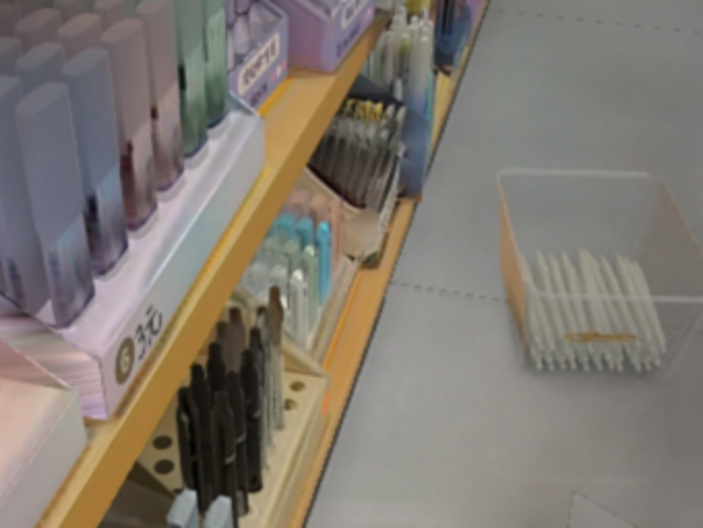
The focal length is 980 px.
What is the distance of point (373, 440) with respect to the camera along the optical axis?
0.766 metres

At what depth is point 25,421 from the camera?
0.915 ft

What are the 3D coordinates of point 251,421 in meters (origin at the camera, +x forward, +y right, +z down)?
(0.489, -0.051, 0.079)

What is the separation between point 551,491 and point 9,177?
543mm

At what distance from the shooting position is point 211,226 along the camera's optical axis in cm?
39.1

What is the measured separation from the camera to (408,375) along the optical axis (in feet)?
2.728

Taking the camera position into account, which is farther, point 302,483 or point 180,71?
point 302,483

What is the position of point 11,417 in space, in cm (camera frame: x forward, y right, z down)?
(28.0, -9.9, 4.4)

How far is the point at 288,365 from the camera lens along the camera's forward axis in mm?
607

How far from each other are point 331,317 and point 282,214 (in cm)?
8.5

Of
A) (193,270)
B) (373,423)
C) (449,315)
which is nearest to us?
(193,270)

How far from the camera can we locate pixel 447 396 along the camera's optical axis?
812 millimetres

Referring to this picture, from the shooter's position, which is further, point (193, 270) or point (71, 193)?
point (193, 270)

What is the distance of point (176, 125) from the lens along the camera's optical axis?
371 millimetres

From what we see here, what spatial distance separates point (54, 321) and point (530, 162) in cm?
91.0

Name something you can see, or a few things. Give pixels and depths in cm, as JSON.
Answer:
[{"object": "slim pen", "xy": [224, 444], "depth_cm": 45.5}]

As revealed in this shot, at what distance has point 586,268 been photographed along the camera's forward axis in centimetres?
91.0

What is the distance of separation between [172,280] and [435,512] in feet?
1.356
